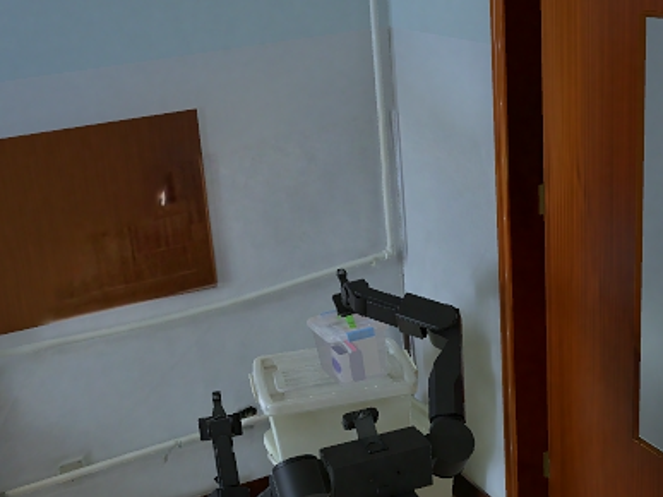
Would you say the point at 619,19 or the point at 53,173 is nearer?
the point at 619,19

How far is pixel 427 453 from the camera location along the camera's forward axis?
2.547m

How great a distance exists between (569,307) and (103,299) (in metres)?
1.492

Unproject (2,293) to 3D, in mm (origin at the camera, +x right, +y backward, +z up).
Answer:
(-1030, -3217, -142)

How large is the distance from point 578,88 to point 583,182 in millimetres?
268

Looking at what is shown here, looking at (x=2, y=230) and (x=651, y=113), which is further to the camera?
(x=2, y=230)

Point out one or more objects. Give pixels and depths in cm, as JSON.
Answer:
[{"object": "white pipe", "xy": [182, 314], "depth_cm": 345.9}, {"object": "small clear box", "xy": [353, 365], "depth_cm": 308.3}]

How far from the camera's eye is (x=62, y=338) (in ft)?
10.871

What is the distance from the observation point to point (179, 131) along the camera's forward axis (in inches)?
130.39

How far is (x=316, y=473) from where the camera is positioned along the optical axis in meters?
2.498

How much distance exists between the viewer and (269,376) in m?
3.351

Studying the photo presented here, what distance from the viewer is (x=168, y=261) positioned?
3419mm

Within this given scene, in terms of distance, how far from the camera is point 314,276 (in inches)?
142.95

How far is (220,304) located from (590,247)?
1278mm

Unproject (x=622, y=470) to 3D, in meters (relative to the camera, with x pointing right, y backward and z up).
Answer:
(0.861, -3.014, -0.656)

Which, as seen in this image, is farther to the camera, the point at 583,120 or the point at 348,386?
the point at 348,386

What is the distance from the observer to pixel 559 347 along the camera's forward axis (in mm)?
3188

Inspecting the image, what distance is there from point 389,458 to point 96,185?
4.442 feet
